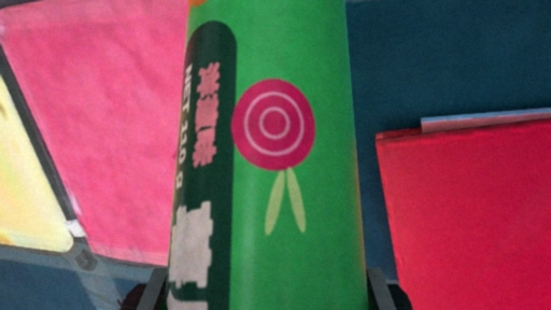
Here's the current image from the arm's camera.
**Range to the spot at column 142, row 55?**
31.9 cm

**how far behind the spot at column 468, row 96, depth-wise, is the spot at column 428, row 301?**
6.9 cm

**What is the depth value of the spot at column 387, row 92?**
28.1 cm

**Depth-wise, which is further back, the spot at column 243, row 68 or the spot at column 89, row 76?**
the spot at column 89, row 76

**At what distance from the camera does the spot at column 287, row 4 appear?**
13.5 cm

